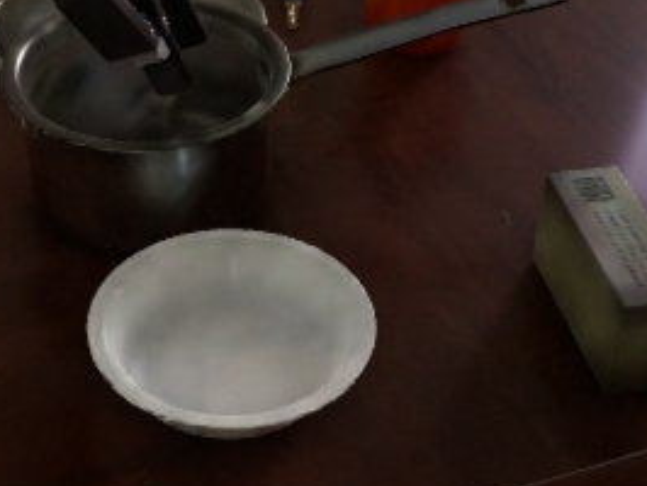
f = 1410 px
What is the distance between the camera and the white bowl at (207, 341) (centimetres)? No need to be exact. 70 cm
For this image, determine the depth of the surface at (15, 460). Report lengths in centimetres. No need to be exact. 64 cm
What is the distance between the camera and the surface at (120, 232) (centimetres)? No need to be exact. 74 cm
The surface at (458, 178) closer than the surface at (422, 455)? no
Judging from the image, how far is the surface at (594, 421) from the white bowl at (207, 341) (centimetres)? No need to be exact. 19 cm
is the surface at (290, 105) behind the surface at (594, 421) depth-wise yes
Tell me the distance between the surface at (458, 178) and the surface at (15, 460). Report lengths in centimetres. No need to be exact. 31 cm
